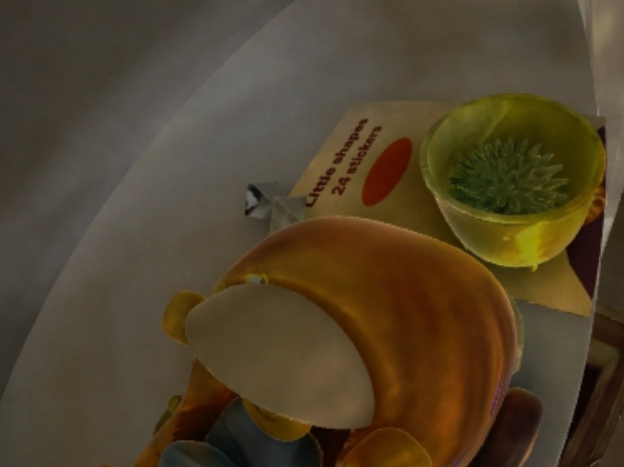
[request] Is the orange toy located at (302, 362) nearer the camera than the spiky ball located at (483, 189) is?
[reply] yep
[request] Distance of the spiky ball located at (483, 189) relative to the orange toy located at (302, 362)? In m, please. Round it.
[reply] roughly 0.08 m
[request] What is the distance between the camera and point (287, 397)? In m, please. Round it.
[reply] roughly 0.05 m
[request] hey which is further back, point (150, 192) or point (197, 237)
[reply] point (150, 192)
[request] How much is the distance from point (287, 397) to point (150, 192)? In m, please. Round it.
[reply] roughly 0.28 m
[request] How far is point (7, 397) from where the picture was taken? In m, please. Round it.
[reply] roughly 0.24 m
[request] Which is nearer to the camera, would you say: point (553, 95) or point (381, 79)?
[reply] point (553, 95)
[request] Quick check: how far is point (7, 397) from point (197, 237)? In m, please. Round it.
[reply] roughly 0.27 m
